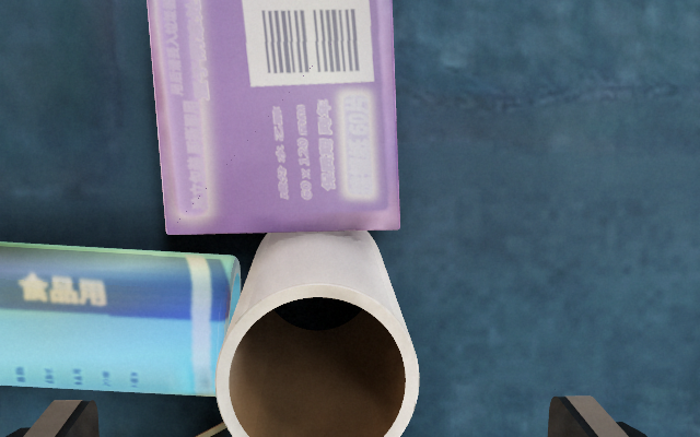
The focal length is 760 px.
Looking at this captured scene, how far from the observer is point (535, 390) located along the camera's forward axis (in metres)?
0.277

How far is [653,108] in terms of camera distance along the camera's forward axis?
0.260 m

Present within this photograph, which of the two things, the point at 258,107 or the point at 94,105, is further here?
the point at 94,105

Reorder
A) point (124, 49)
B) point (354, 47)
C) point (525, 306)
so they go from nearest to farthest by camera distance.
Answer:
point (354, 47) → point (124, 49) → point (525, 306)

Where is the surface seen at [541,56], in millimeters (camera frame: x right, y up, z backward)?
(65, 55, -255)

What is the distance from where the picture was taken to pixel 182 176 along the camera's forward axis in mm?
213

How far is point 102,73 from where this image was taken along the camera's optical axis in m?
0.250

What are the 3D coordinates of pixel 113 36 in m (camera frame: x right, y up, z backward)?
(-0.078, 0.060, -0.248)

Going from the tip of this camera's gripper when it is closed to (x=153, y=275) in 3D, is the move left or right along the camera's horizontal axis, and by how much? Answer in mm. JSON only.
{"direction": "left", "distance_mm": 54}

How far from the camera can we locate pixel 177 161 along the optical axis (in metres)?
0.212

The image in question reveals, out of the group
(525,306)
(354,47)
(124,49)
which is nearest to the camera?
(354,47)

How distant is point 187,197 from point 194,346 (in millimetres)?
44

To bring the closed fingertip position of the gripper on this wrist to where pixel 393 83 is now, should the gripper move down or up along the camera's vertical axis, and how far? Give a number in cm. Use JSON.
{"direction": "up", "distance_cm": 8.0}

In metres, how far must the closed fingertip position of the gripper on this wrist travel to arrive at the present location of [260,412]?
0.043

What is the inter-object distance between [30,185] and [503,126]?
16.2 cm

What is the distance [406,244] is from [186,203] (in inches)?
3.31

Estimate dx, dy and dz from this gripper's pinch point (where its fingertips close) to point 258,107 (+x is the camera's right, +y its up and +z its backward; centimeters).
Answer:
(-2.1, 7.3, -6.1)

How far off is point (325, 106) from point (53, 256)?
96 millimetres

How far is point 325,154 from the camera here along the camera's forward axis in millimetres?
213

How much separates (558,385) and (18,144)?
0.680 feet

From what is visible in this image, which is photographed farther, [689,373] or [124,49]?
[689,373]

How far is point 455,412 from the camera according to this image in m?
0.277

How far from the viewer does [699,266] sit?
27.1 centimetres

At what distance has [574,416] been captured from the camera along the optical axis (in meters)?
0.132

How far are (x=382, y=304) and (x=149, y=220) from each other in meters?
0.121

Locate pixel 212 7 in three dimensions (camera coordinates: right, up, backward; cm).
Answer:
(-3.7, 5.7, -20.5)
